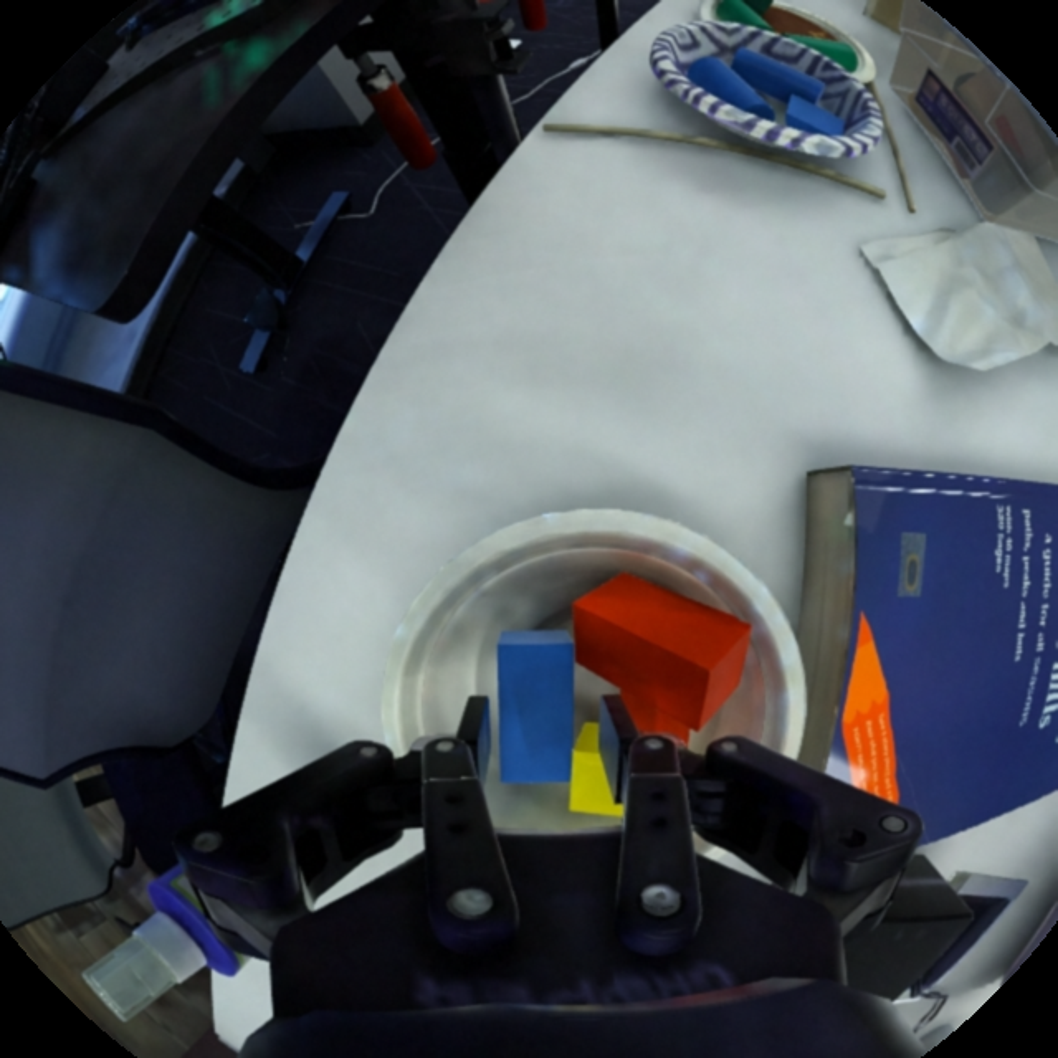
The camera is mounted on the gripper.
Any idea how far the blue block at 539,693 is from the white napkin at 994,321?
I'd say 328 millimetres.
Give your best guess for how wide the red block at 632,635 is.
I'd say 41 millimetres.
